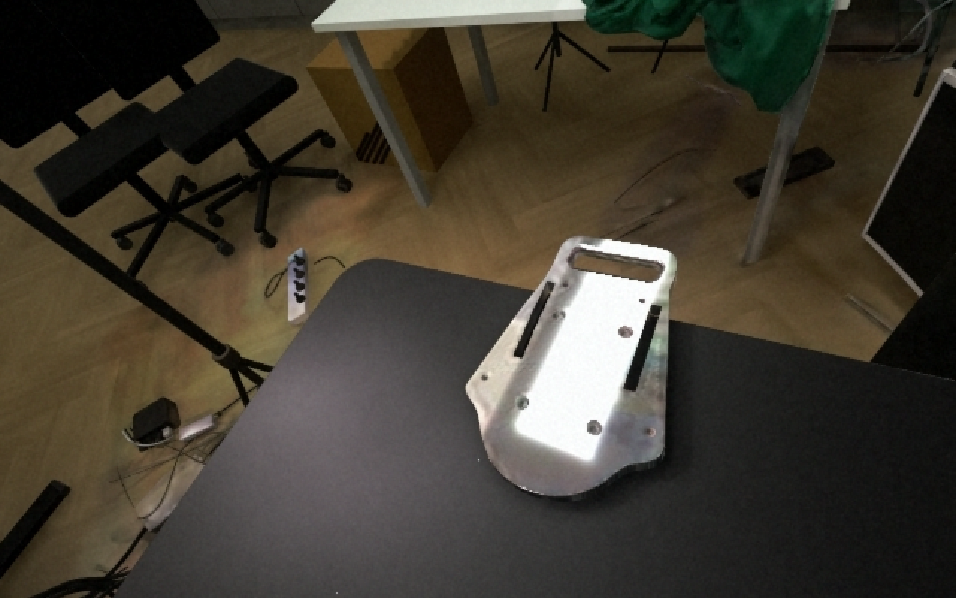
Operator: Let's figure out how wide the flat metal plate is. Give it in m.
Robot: 0.173 m.
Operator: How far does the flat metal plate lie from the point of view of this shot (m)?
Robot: 0.456 m.
